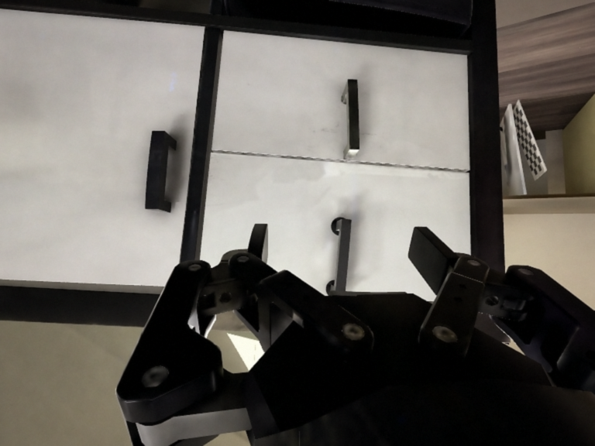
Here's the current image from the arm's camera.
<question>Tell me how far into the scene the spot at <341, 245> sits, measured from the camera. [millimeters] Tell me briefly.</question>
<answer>The spot at <341, 245> appears at a camera distance of 296mm.</answer>
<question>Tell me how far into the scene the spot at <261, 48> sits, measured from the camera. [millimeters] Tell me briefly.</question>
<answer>The spot at <261, 48> appears at a camera distance of 353mm.</answer>
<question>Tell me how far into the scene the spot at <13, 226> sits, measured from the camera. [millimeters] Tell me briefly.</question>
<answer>The spot at <13, 226> appears at a camera distance of 307mm.</answer>
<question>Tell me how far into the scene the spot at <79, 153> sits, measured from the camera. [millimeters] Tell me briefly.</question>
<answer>The spot at <79, 153> appears at a camera distance of 321mm.</answer>
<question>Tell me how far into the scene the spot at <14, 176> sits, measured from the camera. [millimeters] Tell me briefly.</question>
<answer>The spot at <14, 176> appears at a camera distance of 314mm.</answer>
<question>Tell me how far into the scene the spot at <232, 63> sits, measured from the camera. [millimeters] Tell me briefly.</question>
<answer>The spot at <232, 63> appears at a camera distance of 349mm.</answer>
